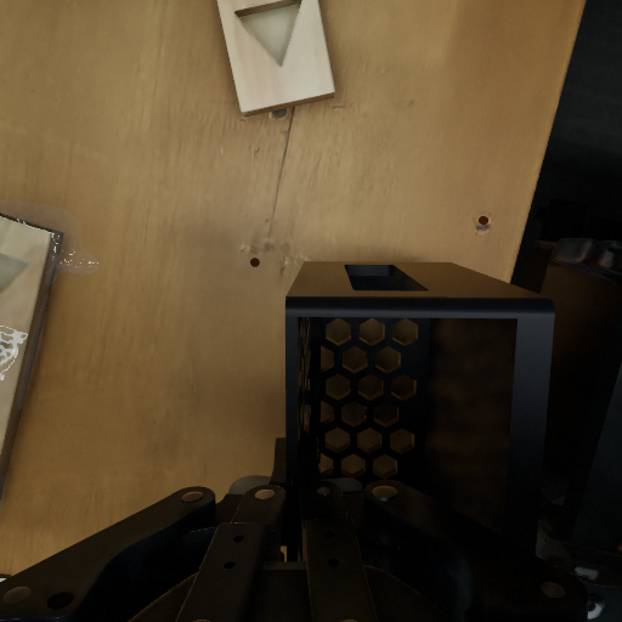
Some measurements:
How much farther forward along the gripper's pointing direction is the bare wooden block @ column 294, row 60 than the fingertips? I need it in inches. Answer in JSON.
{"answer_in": 4.6}

